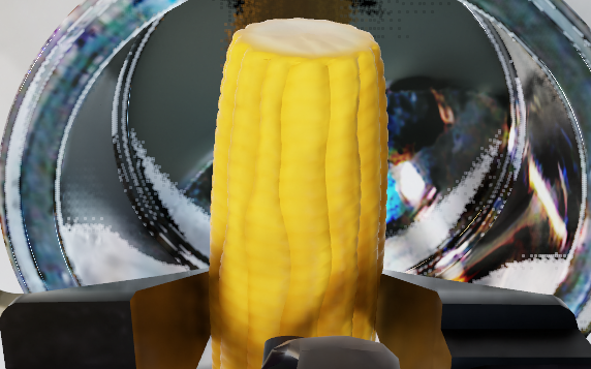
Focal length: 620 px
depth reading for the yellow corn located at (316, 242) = 6.2 inches
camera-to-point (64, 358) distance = 5.4 inches
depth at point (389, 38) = 11.5 inches
